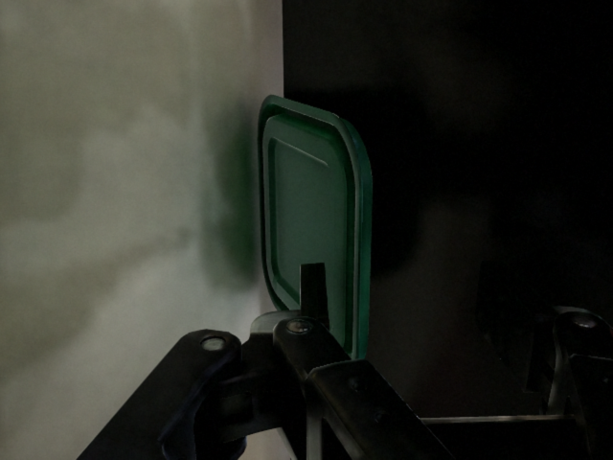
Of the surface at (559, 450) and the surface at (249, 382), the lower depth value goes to the surface at (559, 450).
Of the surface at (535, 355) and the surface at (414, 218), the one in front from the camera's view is the surface at (535, 355).
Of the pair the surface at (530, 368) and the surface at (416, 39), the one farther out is the surface at (416, 39).
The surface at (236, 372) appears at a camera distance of 4.5 inches.
